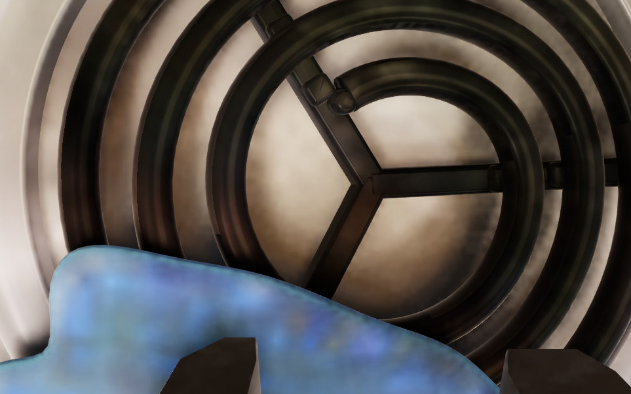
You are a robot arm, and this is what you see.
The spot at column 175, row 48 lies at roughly 0.146 m from the camera.
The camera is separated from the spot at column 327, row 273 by 0.159 m.
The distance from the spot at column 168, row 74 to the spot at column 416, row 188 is 0.046 m.
